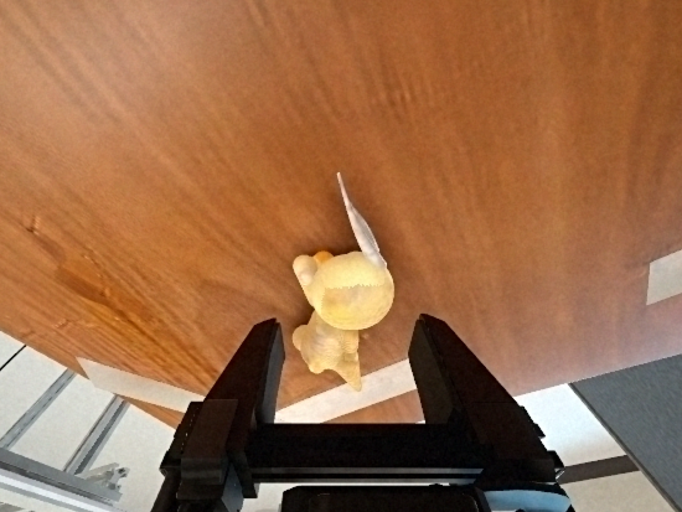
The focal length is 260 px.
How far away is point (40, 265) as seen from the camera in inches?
4.18

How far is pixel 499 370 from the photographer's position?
0.164 meters

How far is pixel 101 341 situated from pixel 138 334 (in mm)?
23

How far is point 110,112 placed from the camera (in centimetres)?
7.8

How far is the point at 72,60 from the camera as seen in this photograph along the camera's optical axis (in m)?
0.071

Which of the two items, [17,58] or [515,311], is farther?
[515,311]

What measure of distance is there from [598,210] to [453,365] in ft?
0.296

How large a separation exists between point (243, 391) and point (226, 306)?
6.4 centimetres

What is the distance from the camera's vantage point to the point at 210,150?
87 millimetres

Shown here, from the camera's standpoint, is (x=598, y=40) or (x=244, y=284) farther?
(x=244, y=284)

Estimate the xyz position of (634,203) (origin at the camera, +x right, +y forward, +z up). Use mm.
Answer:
(115, 109, 21)

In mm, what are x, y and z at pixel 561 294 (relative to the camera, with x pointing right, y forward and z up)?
(106, 133, -18)

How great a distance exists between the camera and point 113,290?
0.379 ft

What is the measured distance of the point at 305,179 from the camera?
94mm

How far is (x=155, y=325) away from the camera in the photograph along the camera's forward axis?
12.9 cm

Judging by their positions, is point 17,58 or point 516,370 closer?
point 17,58
